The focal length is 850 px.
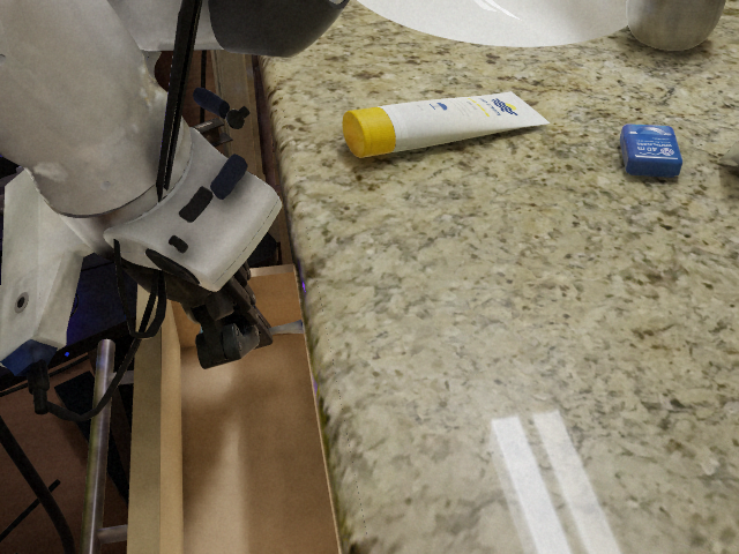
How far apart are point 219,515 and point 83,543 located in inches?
4.23

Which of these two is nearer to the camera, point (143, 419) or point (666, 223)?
point (143, 419)

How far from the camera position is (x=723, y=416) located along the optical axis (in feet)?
1.508

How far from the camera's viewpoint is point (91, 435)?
1.799ft

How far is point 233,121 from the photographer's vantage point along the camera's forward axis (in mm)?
477

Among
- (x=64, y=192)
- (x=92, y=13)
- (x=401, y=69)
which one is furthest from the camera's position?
(x=401, y=69)

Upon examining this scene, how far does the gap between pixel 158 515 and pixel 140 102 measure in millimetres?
224

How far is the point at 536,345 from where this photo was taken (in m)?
0.500

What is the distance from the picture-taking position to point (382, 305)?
1.725 feet

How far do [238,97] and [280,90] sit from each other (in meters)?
0.803

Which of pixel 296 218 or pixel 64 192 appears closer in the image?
pixel 64 192

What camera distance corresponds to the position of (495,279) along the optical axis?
21.41 inches

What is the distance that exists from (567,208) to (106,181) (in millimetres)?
324

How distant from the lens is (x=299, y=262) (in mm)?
563

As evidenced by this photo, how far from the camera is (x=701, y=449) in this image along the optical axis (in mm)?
443

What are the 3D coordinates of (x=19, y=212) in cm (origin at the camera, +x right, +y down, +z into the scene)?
(-21.5, -3.9, 52.0)

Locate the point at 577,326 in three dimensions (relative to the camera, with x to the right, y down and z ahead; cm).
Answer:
(12.6, 3.0, 51.2)
